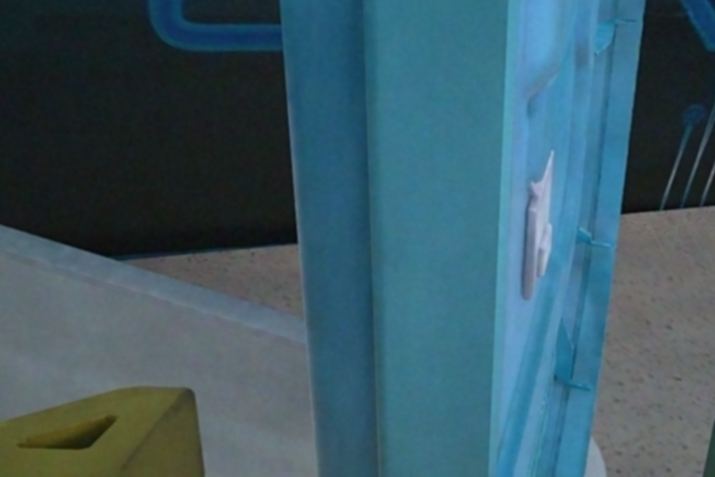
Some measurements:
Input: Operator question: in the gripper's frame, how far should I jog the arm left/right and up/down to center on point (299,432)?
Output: left 0.067 metres, down 0.225 metres
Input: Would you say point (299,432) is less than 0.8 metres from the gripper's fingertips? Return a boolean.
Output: true
